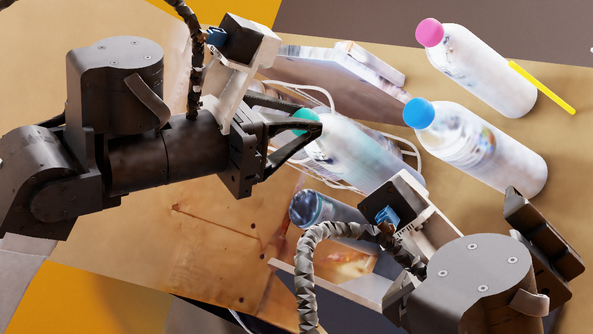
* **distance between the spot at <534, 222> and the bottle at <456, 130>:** 24.4cm
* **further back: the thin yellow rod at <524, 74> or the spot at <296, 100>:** The spot at <296, 100>
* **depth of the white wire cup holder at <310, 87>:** 99.1cm
